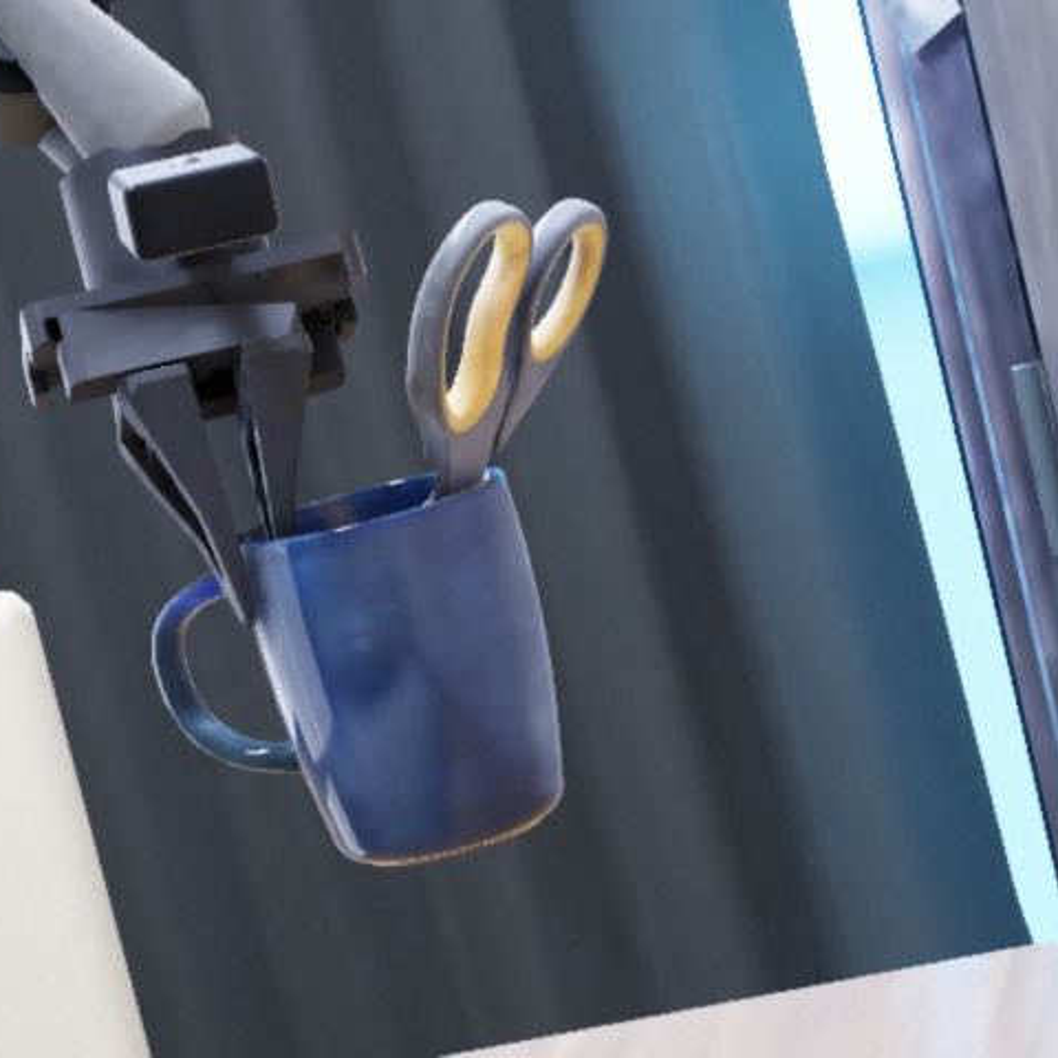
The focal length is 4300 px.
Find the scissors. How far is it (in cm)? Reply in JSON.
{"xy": [463, 441], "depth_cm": 126.0}
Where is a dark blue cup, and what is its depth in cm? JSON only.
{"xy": [446, 635], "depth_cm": 125.9}
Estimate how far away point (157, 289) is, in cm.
126.7
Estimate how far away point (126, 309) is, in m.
1.26
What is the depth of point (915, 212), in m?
2.79
